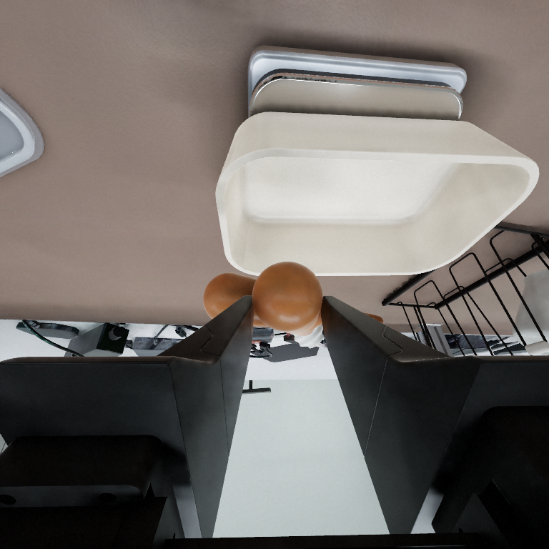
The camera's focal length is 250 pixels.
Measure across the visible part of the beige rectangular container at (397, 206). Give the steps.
Physical span ≈ 20.0 cm
Edge pixels: (215, 194), (529, 194)
Span in the image = 529 - 215 = 314 px
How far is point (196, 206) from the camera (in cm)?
27.4
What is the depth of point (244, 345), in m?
0.085
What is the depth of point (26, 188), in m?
0.244
